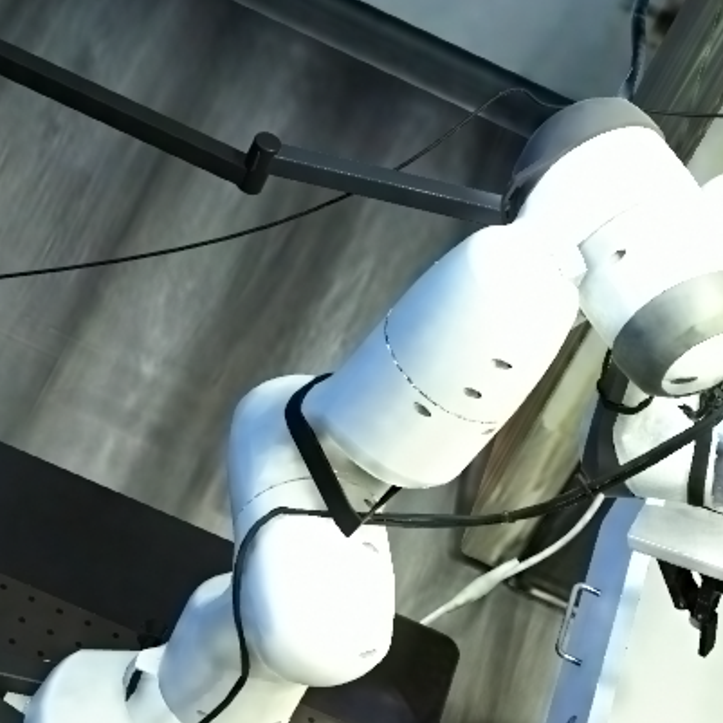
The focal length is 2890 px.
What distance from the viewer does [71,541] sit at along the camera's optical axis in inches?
97.57

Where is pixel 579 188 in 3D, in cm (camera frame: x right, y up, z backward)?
(14.6, 11.5, -193.8)

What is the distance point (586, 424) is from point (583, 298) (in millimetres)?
374

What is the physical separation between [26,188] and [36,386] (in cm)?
38.9

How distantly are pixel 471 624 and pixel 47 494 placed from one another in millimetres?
1412

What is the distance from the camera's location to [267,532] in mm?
2035

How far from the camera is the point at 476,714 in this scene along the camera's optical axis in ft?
12.220

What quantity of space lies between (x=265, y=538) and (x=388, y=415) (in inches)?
5.66

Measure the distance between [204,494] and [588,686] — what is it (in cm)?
121.6

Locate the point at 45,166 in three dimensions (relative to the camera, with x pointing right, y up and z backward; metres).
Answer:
(-0.453, 0.280, -4.170)

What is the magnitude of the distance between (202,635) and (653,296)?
0.455 m

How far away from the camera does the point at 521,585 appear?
388.7 centimetres

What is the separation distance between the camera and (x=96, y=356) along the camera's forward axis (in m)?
3.936

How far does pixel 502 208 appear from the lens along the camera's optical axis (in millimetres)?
1980

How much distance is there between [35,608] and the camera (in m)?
2.398

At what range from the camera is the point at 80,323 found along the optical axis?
13.022 ft

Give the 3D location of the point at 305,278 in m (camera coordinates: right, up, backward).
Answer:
(-0.081, 0.120, -4.201)

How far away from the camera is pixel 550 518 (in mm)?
3801
